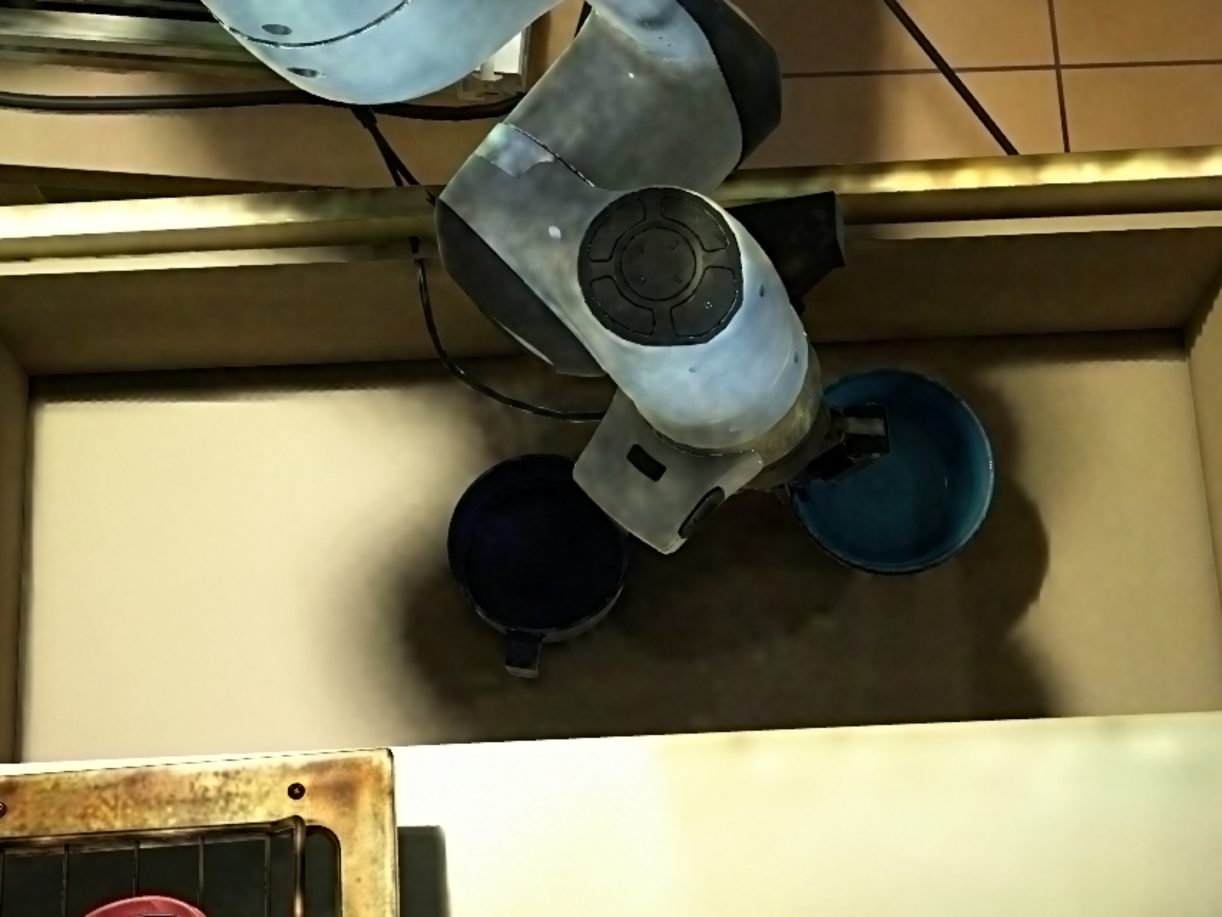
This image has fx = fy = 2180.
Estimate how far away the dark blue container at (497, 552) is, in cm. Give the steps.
Physical span ≈ 11.0 cm
Opposite edges: (475, 478), (590, 628)
Span in pixels = √((590 − 475)² + (628 − 478)²) = 189 px
Depth = focal length × physical span / span in pixels = 2180 × 11.0 / 189 = 126.9 cm
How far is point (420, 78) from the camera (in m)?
0.80
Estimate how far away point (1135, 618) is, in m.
1.30
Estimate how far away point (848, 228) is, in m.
1.21
